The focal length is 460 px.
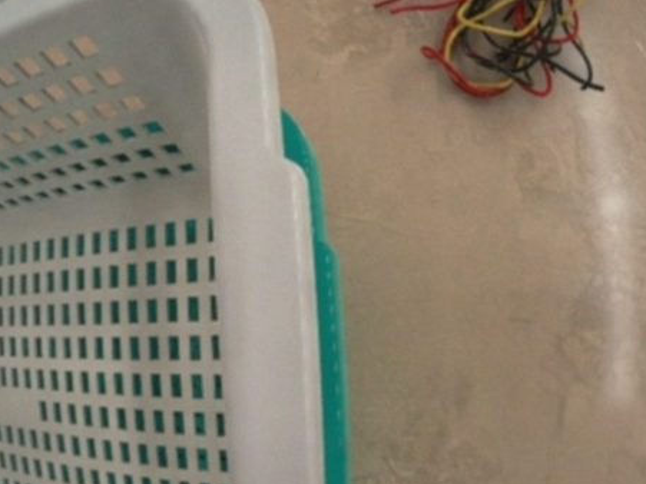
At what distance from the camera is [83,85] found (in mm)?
324

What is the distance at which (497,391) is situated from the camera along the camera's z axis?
0.24 meters

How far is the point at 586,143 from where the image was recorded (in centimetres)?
25.0

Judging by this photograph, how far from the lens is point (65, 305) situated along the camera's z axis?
0.910ft

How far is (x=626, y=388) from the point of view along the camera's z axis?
22.4cm

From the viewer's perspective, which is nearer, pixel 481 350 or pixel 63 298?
pixel 63 298

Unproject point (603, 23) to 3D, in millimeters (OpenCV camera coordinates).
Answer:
(200, -156, 258)

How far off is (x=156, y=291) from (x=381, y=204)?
14.1cm

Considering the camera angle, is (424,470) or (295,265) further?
(424,470)

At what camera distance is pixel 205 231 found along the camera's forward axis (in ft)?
0.59

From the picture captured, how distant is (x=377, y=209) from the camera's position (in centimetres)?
26.7

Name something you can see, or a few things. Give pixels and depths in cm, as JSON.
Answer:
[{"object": "white basket", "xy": [161, 53], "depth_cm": 10.8}]

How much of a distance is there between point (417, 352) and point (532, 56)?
0.581 feet

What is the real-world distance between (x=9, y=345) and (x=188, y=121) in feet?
0.51

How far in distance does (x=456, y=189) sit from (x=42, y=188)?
218 mm

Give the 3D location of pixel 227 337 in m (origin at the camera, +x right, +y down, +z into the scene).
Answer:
(-0.016, 0.015, 0.072)

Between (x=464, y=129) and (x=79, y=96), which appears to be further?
(x=464, y=129)

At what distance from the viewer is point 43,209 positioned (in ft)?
0.62
